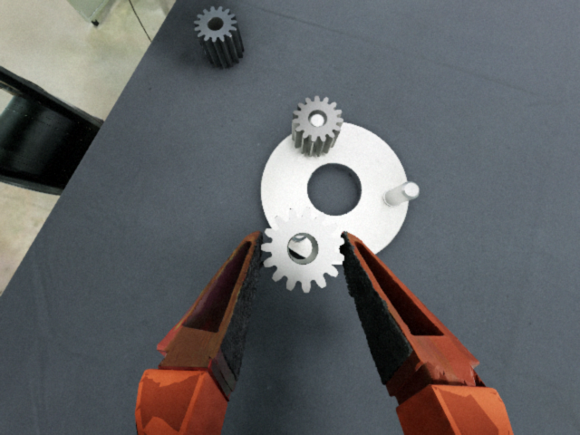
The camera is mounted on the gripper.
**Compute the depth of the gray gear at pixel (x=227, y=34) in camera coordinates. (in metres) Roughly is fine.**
0.16 m

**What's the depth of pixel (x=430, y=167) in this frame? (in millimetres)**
169 mm

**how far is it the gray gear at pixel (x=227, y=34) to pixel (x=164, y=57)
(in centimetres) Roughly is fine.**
8 cm

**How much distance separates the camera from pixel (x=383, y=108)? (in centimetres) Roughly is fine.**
18 cm

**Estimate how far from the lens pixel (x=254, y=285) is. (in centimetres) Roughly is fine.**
7 cm

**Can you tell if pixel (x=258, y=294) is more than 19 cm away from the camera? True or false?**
false

